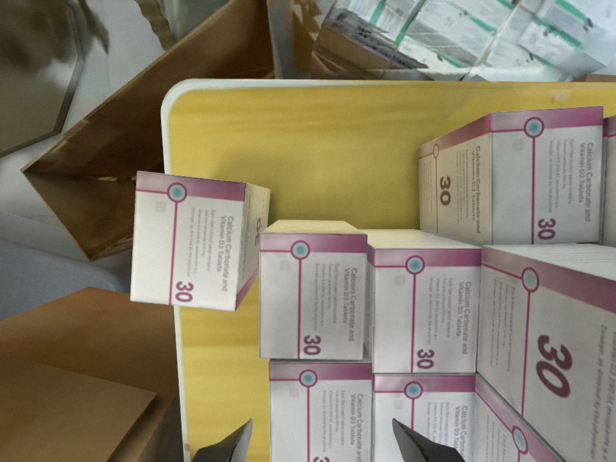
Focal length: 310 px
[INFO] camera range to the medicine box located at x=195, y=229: 14.6 cm
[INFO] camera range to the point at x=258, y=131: 23.3 cm
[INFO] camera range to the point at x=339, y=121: 23.2 cm
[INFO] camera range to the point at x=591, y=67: 44.9 cm
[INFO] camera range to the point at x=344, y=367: 15.2 cm
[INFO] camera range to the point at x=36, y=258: 62.3 cm
